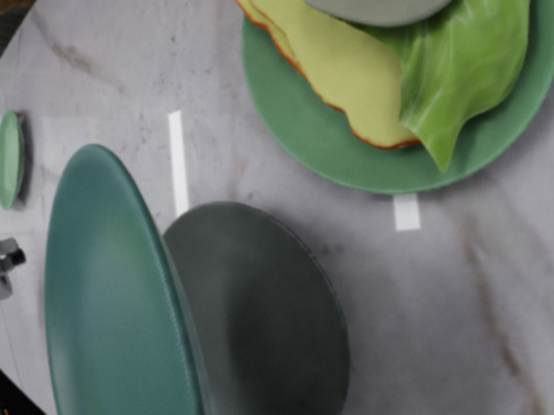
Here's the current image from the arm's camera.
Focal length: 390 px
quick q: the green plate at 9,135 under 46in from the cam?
Yes.
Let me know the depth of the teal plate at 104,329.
156mm.
